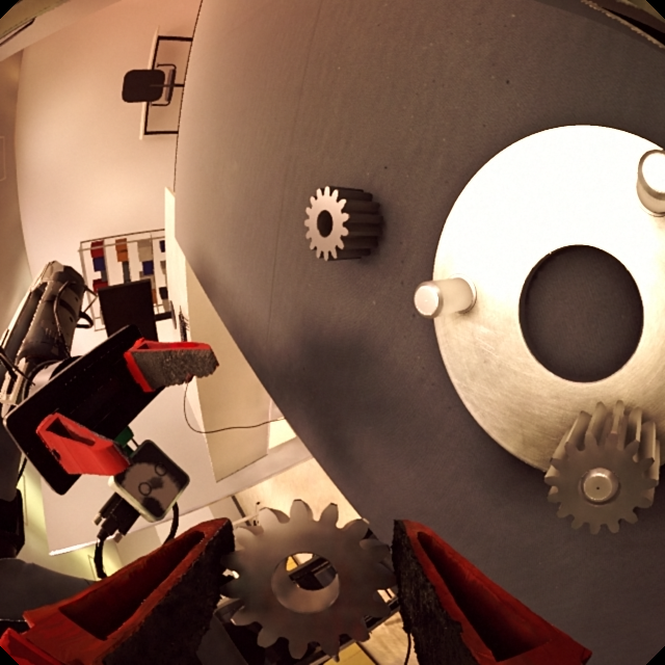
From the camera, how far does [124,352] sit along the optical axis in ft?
0.542

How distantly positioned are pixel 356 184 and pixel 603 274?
0.465ft

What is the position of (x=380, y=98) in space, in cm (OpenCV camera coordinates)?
(2.7, -13.2, 14.2)

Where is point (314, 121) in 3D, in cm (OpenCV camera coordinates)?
(-1.3, -15.3, 19.2)

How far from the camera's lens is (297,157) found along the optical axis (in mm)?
218

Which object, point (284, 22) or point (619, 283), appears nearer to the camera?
point (619, 283)

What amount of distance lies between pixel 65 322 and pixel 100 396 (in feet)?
0.723

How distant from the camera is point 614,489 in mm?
62

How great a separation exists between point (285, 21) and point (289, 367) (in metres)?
0.339

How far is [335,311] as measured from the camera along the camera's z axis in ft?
0.722

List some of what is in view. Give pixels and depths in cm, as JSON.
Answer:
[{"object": "gear", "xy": [263, 605], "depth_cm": 5.2}]

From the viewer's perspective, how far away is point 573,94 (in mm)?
69

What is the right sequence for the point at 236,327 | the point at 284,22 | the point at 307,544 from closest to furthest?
the point at 307,544
the point at 284,22
the point at 236,327

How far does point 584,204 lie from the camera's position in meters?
0.077

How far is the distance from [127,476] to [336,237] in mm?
190

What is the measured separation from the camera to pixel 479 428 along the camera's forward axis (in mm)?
141

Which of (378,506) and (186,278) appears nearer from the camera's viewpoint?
(378,506)

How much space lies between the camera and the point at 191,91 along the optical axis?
451 millimetres
